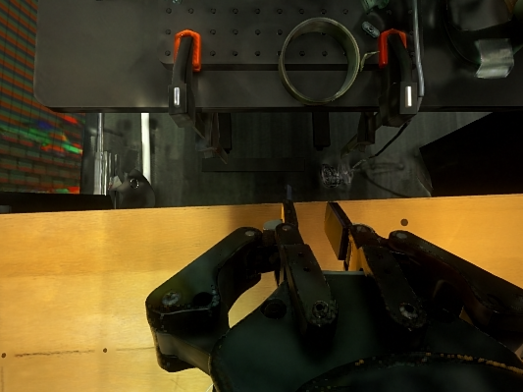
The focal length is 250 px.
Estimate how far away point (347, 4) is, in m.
0.287
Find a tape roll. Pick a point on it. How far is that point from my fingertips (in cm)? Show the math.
Where the fingertips would meet: pixel (308, 214), depth ≈ 17.1 cm
Tape roll: pixel (323, 27), depth ≈ 26.3 cm
Forward = object depth − fingertip depth = 26.3 − 17.1 = 9.2 cm
Right of the fingertips ≈ 2.7 cm
Down from the fingertips ≈ -19.2 cm
Total distance = √(forward² + right² + down²) = √(9.2² + 2.7² + (-19.2)²) = 21.5 cm
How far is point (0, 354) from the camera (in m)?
0.252
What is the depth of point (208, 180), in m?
1.130
